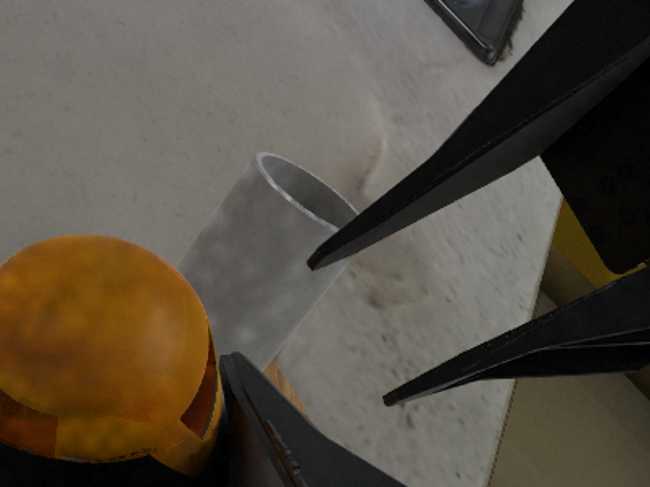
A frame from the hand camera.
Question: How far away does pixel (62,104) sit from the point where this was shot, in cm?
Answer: roughly 50 cm

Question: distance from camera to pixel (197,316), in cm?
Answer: roughly 11 cm

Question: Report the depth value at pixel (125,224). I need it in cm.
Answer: roughly 50 cm

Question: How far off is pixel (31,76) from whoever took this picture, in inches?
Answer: roughly 20 in

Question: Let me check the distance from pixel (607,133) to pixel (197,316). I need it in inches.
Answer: roughly 9 in

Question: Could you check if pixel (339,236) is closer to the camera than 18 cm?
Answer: no

